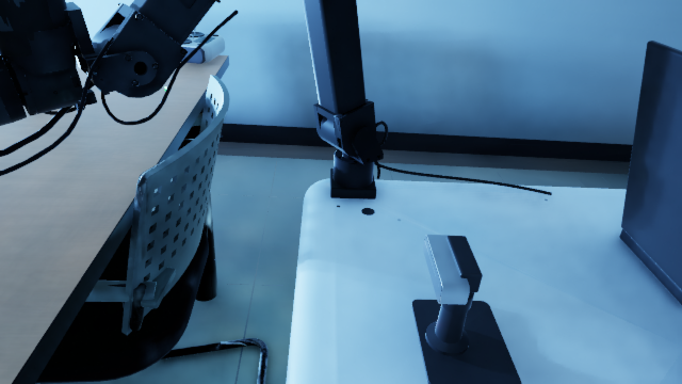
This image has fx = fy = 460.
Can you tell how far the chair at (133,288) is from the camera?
680 mm.

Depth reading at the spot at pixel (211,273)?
1461 mm.

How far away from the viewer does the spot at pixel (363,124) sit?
623 mm.

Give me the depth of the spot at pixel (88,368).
759 mm.

